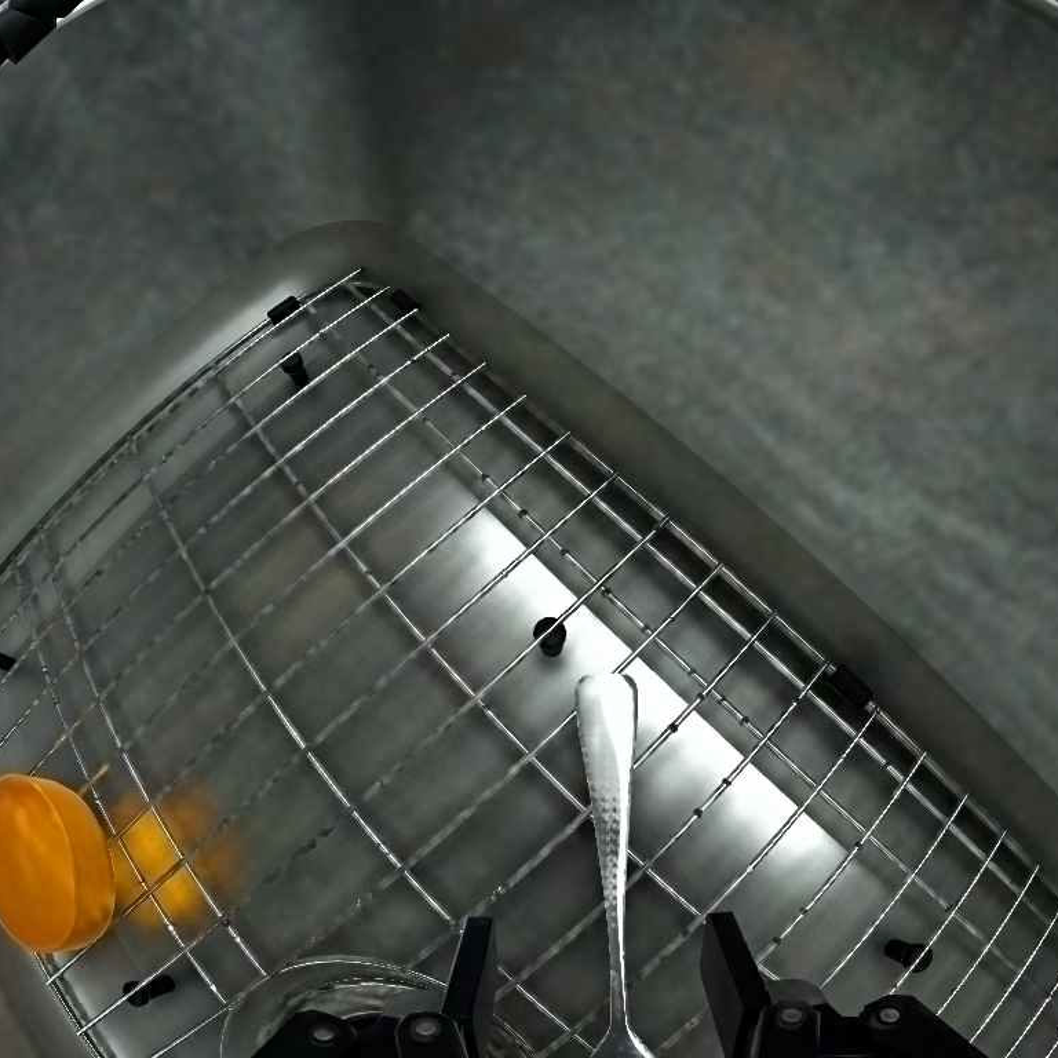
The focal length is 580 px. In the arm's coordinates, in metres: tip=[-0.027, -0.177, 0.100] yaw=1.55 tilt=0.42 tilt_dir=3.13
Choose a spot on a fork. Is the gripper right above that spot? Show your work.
Fork: at (599, 745)
Going straight down, the gripper lands at: (591, 892)
Offset right in the image ≈ 0.002 m
Offset up in the image ≈ 0.054 m
Image right, in the arm's axes = (cos(yaw), sin(yaw)) = (cos(1.55), sin(1.55)) = (0.021, 1.000)
Image up, in the arm's axes = (-sin(yaw), cos(yaw)) = (-1.000, 0.021)
Move = offset right × image right + offset up × image up = 0.002 × (0.021, 1.000) + 0.054 × (-1.000, 0.021) = (-0.054, 0.003) m
New position = tip + move = (-0.027, -0.177) + (-0.054, 0.003) = (-0.081, -0.174) m
Distance to move = √((-0.054)² + 0.003²) = 0.054 m
Lined up (within 0.02 m)? 0.054 ≥ 0.02, so no
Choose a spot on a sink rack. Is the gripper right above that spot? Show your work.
Sink rack: at (911, 956)
Going straight down, the gripper lands at: (591, 892)
Offset right in the image ≈ 0.116 m
Offset up in the image ≈ -0.037 m
Image right, in the arm's axes = (cos(yaw), sin(yaw)) = (cos(1.55), sin(1.55)) = (0.021, 1.000)
Image up, in the arm's axes = (-sin(yaw), cos(yaw)) = (-1.000, 0.021)
Move = offset right × image right + offset up × image up = 0.116 × (0.021, 1.000) + (-0.037) × (-1.000, 0.021) = (0.039, 0.115) m
New position = tip + move = (-0.027, -0.177) + (0.039, 0.115) = (0.012, -0.062) m
Distance to move = √(0.039² + 0.115²) = 0.121 m
Lined up (within 0.02 m)? 0.121 ≥ 0.02, so no
